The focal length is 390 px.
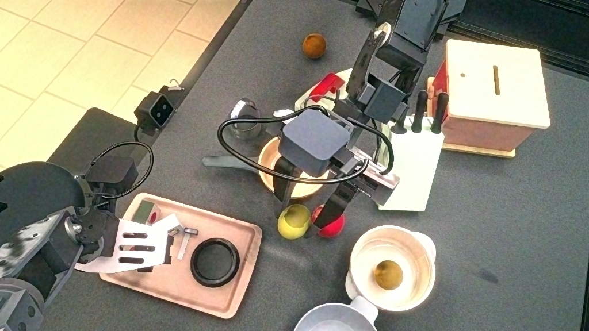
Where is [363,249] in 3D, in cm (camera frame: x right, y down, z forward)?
(10.6, 13.0, 60.5)

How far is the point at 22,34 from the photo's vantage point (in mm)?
1774

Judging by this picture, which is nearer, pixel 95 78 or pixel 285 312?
pixel 285 312

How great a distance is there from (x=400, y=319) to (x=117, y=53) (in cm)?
166.2

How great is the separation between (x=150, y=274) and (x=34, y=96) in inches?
56.35

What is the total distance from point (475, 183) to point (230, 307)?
0.444 meters

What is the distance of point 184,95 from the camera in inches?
28.66

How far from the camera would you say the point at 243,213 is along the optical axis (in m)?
0.632

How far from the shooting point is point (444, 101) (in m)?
0.520

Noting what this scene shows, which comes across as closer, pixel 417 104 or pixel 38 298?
pixel 38 298

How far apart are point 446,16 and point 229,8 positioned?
5.462ft

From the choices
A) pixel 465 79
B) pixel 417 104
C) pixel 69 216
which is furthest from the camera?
pixel 465 79

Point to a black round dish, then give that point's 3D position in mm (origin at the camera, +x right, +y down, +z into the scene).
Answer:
(218,270), at (-114, 157, 585)

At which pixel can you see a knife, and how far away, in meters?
(417, 127), 0.543 meters

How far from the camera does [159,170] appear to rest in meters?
0.663

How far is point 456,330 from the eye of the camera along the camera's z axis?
1.844 feet

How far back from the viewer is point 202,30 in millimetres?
1799

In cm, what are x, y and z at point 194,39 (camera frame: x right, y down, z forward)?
(-45.2, -57.2, 177.5)

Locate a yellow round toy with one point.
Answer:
(297,223)

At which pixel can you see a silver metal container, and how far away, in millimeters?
(236, 112), 634 millimeters

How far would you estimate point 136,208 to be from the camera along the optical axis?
61.8cm

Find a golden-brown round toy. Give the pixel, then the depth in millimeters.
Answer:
(387, 269), 555 millimeters
